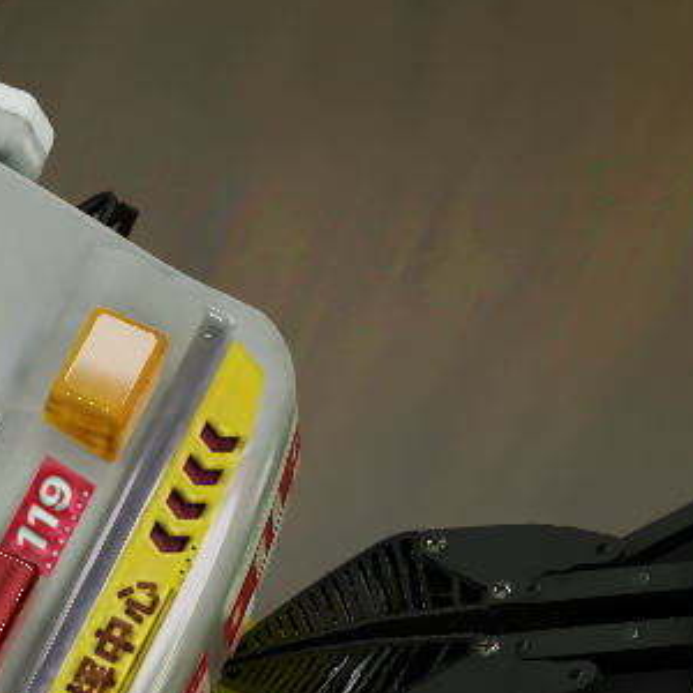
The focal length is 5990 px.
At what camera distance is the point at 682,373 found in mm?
1498

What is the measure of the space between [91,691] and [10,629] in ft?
0.084

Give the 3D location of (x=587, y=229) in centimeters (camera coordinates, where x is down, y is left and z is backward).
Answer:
(-3.0, -6.1, -152.5)

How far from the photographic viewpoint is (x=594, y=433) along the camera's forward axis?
1481 millimetres

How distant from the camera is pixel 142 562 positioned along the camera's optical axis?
1.264 metres

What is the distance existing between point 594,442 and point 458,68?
0.418 feet

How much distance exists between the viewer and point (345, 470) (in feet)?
4.798

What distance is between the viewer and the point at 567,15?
1574mm

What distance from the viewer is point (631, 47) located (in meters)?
1.570

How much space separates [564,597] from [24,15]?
0.308 meters

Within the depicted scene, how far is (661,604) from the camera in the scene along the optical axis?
1303 millimetres

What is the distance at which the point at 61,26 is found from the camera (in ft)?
5.077

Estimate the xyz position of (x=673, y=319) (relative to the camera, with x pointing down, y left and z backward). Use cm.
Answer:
(-0.7, -8.2, -150.9)

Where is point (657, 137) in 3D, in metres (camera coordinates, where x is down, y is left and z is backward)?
(-0.054, -0.080, -1.549)

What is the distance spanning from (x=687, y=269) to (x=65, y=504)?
300 mm

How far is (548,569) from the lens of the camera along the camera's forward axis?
131.5cm
